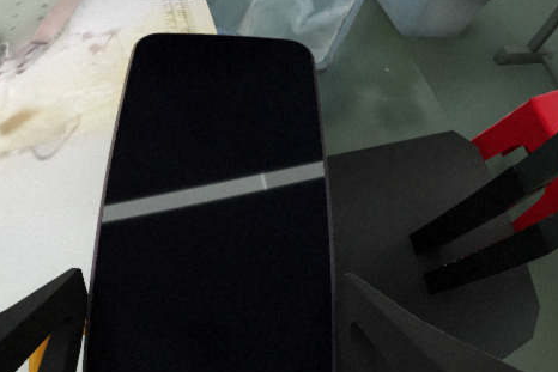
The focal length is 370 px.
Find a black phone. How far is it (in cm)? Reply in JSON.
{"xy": [243, 171], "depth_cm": 12.5}
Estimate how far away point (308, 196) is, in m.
0.122
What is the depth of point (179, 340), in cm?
10.1
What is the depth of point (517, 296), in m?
0.681
